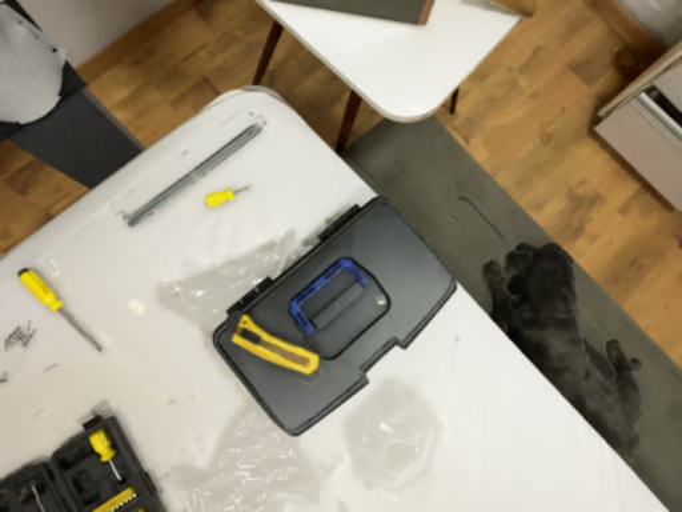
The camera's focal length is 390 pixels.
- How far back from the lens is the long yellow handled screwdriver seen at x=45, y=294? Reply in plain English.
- 67.1 cm or so.
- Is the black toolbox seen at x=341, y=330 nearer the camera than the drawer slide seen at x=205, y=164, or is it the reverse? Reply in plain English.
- The black toolbox is the nearer one.
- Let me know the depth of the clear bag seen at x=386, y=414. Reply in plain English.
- About 65.3 cm from the camera.
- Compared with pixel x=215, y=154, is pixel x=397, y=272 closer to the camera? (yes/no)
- Yes.
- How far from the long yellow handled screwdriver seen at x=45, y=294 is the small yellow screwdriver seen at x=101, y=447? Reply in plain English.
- approx 27.7 cm
